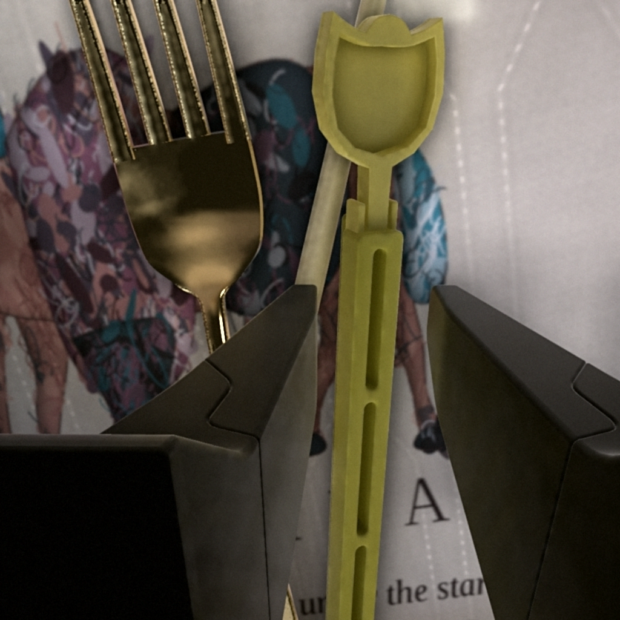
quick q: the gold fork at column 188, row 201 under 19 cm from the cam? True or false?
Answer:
True.
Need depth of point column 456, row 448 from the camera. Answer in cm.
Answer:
9.2
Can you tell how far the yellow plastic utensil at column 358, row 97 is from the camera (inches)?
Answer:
4.2
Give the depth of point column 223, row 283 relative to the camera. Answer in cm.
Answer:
12.1
